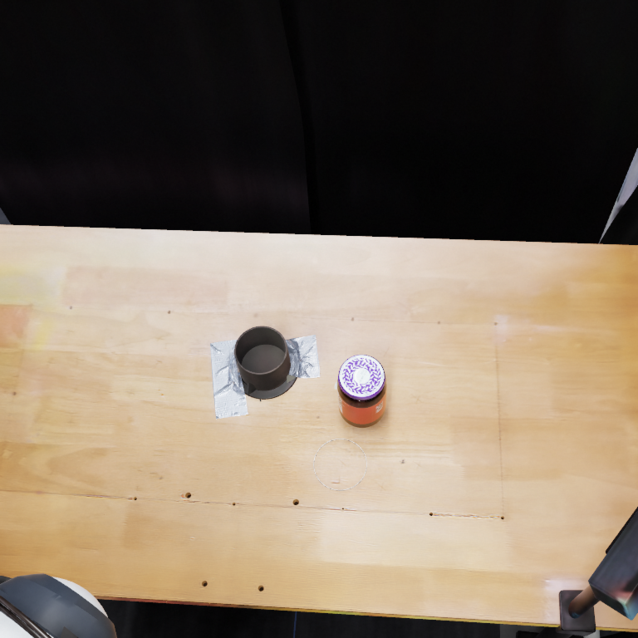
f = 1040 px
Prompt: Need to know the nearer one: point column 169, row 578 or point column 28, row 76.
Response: point column 169, row 578

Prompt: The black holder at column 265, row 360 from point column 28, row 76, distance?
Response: 0.67m

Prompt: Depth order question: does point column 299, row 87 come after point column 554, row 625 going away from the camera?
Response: yep

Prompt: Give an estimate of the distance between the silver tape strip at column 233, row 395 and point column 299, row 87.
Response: 0.61m

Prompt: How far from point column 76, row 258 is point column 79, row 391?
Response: 0.23m

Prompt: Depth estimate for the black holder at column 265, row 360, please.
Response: 1.60m

